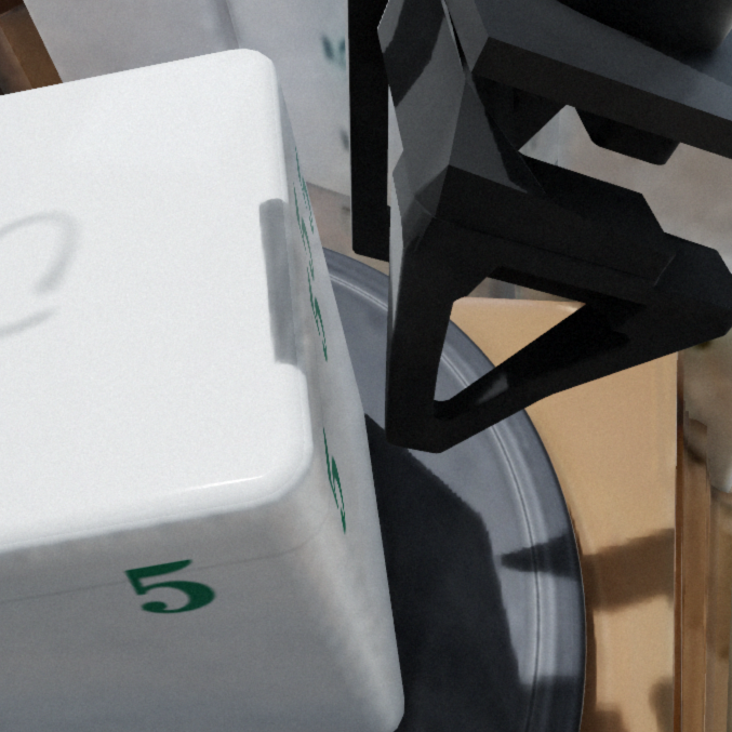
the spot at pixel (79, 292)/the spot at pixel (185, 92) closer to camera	The spot at pixel (79, 292).
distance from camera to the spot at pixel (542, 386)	19.0 centimetres.
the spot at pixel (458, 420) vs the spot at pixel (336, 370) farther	The spot at pixel (336, 370).
